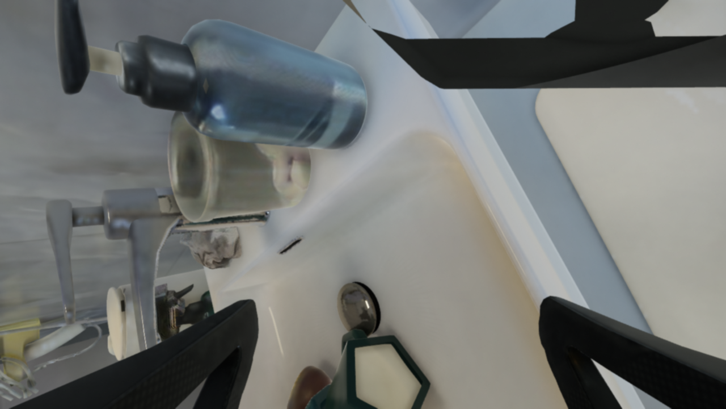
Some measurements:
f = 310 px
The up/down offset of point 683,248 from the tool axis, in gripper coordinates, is 3 cm down.
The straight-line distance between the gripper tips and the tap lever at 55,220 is 27 cm.
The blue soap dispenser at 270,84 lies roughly 14 cm from the fingertips.
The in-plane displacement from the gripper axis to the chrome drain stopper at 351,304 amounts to 2 cm left and 18 cm down.
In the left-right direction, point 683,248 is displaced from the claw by 20 cm right.
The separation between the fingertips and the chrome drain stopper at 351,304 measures 28 cm.
